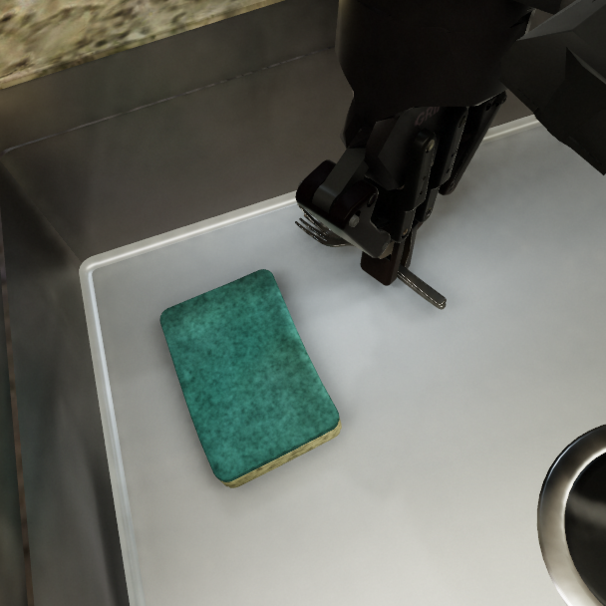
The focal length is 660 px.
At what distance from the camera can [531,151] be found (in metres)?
0.428

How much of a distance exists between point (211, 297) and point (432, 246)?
5.39 inches

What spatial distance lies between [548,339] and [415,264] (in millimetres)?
87

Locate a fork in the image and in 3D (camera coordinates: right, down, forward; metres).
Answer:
(433, 297), at (0.070, -0.003, 0.354)

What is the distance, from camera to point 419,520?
1.081 ft

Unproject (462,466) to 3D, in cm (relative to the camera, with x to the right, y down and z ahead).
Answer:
(8.2, 8.4, 33.9)

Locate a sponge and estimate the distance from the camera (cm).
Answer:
(244, 398), 34.9 cm

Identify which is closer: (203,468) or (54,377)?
(54,377)

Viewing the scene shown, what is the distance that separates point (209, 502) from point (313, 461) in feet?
0.192

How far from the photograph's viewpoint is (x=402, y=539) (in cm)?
32.6

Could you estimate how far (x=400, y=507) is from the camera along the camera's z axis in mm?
334

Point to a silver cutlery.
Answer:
(334,242)

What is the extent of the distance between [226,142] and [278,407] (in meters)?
0.152

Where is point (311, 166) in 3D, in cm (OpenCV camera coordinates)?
(0.5, -8.5, 41.4)

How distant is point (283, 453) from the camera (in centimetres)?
33.4

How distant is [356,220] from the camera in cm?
27.0

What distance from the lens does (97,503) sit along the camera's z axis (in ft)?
1.059

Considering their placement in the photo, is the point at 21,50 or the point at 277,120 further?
the point at 277,120

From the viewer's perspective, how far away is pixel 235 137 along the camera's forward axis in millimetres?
374

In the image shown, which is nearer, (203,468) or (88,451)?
(88,451)
